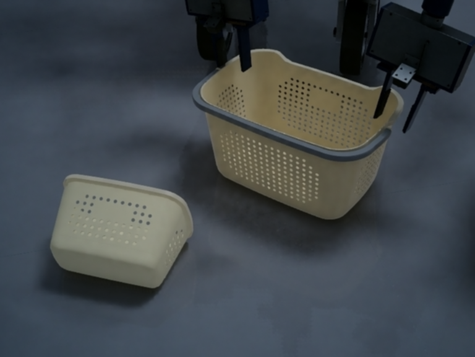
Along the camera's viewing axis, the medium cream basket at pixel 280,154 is 4.1 ft out.
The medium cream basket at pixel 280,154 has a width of 1.2 ft.
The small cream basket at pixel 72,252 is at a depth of 3.8 ft.
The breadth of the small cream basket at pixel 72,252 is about 0.7 ft.
